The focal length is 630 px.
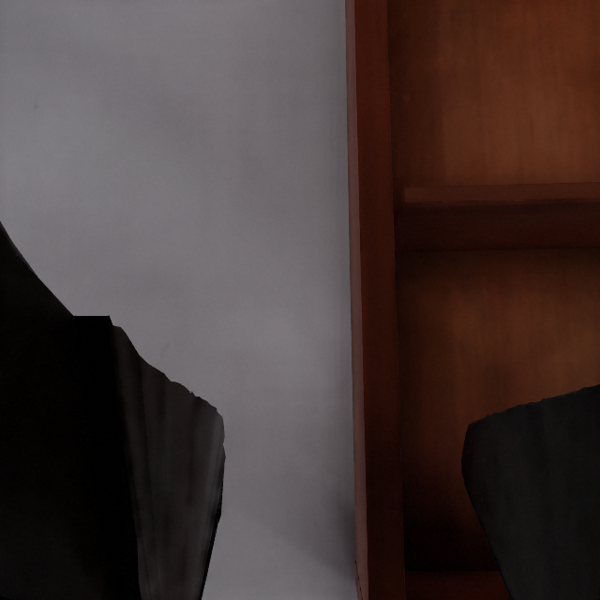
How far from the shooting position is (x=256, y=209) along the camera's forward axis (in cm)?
18.2

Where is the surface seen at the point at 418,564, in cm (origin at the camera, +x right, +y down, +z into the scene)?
(2.9, 6.5, 15.5)

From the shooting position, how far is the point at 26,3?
0.19 m

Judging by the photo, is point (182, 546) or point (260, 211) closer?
point (182, 546)

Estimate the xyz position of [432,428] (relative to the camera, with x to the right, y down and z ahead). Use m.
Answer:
(0.033, 0.032, 0.159)

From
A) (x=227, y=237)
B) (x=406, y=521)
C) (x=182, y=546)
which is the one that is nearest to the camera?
(x=182, y=546)

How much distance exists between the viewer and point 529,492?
0.08m

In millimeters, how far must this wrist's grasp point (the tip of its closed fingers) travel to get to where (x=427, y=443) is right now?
57

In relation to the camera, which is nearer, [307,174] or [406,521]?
[406,521]

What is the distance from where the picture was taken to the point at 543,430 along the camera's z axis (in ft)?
0.26

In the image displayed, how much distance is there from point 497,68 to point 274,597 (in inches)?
6.06

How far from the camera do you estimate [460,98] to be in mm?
172

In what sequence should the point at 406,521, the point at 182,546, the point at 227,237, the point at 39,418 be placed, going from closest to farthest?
the point at 39,418
the point at 182,546
the point at 406,521
the point at 227,237

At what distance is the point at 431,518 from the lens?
0.16 meters

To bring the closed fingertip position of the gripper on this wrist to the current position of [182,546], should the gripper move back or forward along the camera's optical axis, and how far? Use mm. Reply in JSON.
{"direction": "back", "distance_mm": 34}

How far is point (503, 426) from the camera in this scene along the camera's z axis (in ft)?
0.30

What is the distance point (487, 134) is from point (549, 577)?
0.12m

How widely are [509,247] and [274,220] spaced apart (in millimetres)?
65

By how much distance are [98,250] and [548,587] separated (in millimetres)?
145

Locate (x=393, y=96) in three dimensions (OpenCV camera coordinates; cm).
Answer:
(2.5, -5.6, 17.3)

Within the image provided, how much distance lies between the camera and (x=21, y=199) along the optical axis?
0.18m

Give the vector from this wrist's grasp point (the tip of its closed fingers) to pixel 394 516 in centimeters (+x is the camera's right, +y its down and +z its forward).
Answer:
(0.9, 2.0, 0.4)

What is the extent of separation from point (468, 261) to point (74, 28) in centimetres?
13.7

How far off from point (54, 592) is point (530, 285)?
14.4 centimetres

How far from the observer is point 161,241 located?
7.14 inches

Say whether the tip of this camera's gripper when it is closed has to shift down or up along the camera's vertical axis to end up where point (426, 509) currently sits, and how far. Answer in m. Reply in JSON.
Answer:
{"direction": "down", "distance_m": 0.033}

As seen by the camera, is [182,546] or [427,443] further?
[427,443]
